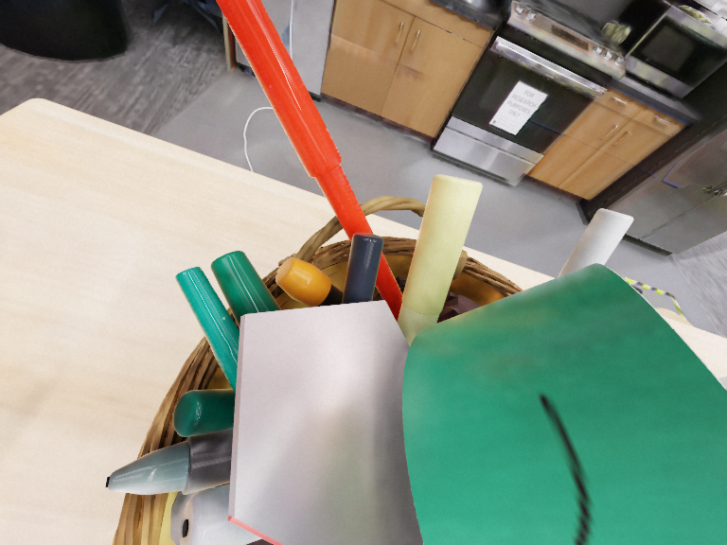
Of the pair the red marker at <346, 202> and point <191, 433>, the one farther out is the red marker at <346, 202>.
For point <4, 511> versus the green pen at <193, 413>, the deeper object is point <4, 511>.
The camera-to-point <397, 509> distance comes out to 0.06m.
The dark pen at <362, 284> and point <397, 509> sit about 0.05m from each other.
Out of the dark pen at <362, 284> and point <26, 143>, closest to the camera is the dark pen at <362, 284>.
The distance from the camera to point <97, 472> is 0.14m.
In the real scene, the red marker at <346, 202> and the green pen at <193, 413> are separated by 0.06m, point to point.
